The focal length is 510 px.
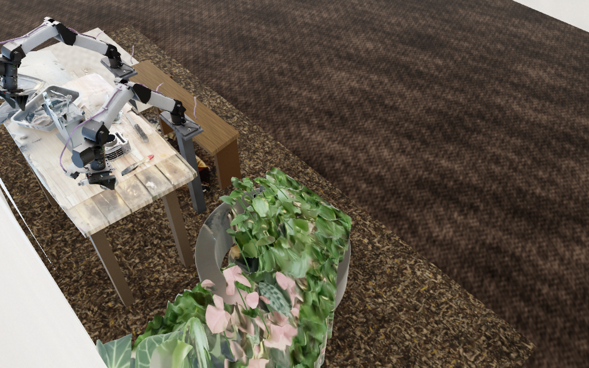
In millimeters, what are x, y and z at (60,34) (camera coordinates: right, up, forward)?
(-1056, 672, 2287)

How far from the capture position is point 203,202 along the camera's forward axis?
9.145ft

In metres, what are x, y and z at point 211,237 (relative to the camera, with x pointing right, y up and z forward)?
(-0.396, -0.253, 2.418)

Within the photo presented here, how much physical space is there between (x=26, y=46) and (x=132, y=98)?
0.60 m

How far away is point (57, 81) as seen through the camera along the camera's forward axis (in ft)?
9.35

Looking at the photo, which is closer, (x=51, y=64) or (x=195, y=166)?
(x=195, y=166)

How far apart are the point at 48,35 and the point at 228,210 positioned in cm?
113.4

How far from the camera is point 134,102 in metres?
2.85

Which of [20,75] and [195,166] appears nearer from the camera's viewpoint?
[195,166]

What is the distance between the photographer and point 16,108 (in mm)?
2410

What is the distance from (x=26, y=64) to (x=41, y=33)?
861 mm

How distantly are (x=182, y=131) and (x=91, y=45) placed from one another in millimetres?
658

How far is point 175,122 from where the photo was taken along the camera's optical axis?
2336mm

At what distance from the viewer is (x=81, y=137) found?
7.234 ft

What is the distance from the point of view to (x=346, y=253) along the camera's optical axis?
235.4 centimetres

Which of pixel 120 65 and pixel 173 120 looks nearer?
pixel 173 120

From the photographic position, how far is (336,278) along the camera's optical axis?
2266mm

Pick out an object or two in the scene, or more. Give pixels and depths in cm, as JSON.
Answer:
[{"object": "large grey engine block", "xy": [62, 111], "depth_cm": 215.5}]
